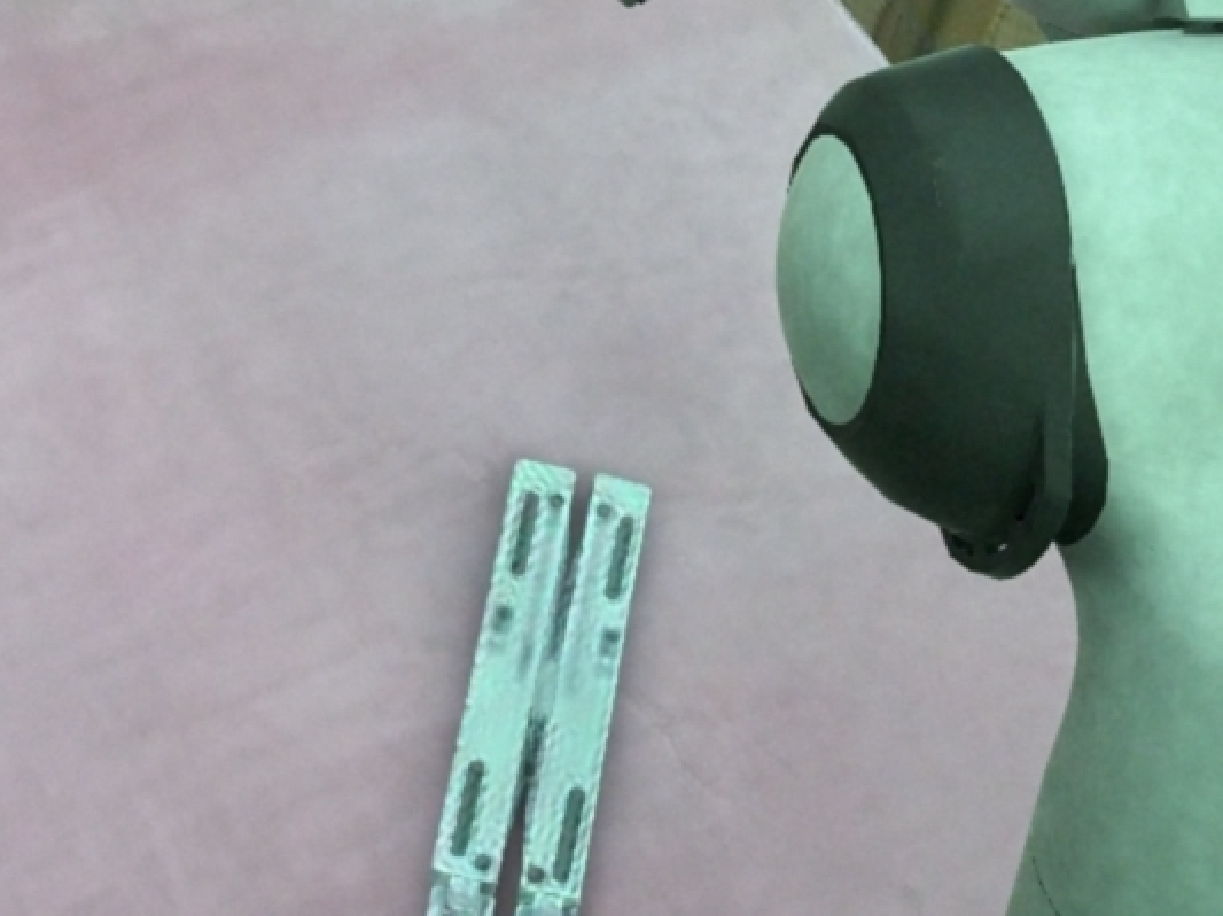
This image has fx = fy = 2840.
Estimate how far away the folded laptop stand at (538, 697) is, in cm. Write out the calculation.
Actual size ≈ 6.6 cm
Endpoints: (468, 686), (612, 710)
Apparent size = √((612 - 468)² + (710 - 686)²) = 146 px
Distance from the camera = focal length × actual size / apparent size = 2840 × 6.6 / 146 = 128.4 cm
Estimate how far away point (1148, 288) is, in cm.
61.4
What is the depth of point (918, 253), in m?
0.614
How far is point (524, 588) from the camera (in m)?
1.307
